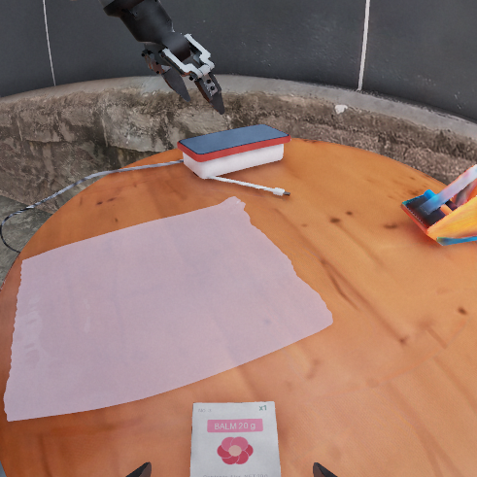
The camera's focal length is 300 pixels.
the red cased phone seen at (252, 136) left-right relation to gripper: right
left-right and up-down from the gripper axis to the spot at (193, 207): left: 4.7 centimeters, then up: 17.9 centimeters
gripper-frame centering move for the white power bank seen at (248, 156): right: 2.2 centimeters, then up: 27.0 centimeters
